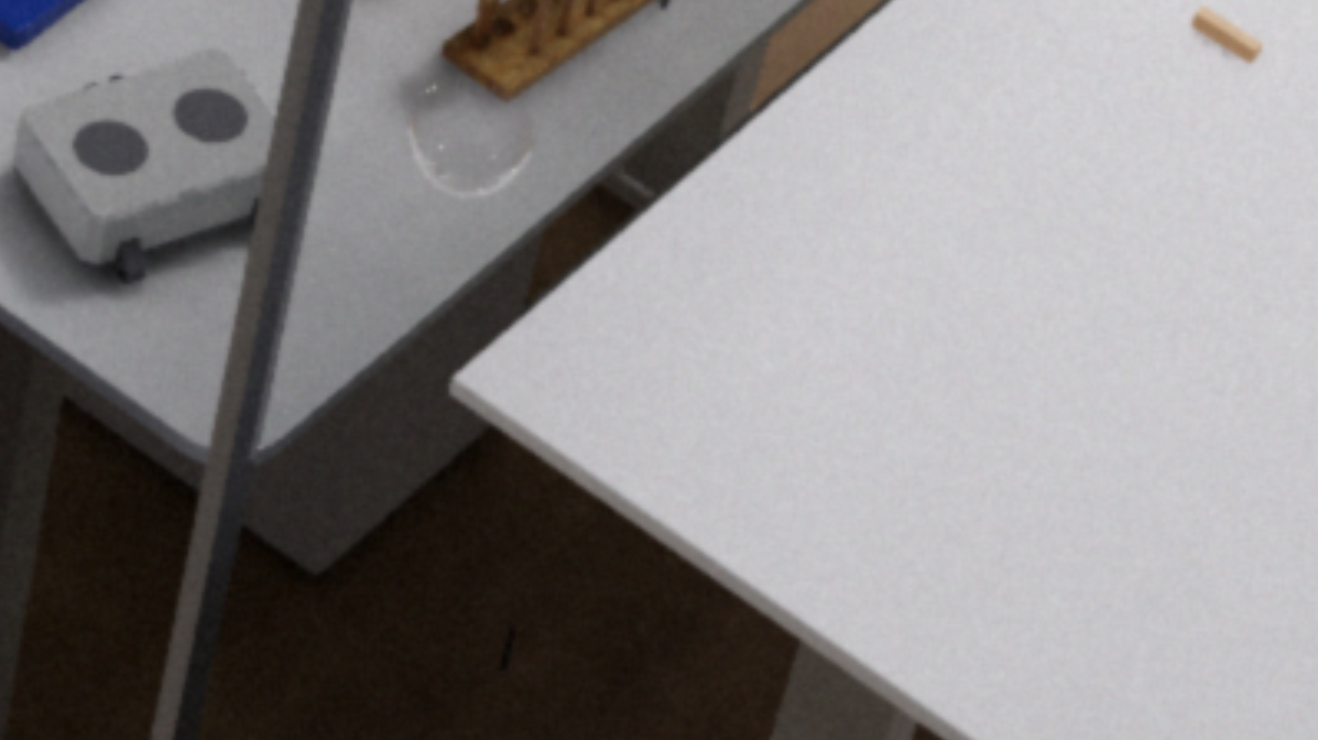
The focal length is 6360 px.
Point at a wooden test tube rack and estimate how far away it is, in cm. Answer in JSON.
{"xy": [536, 31], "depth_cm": 436.3}
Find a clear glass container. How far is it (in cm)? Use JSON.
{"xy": [460, 120], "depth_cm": 432.3}
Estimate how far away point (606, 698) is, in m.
4.991
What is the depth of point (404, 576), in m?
5.044
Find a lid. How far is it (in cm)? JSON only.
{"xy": [146, 127], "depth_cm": 421.1}
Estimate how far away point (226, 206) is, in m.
4.209
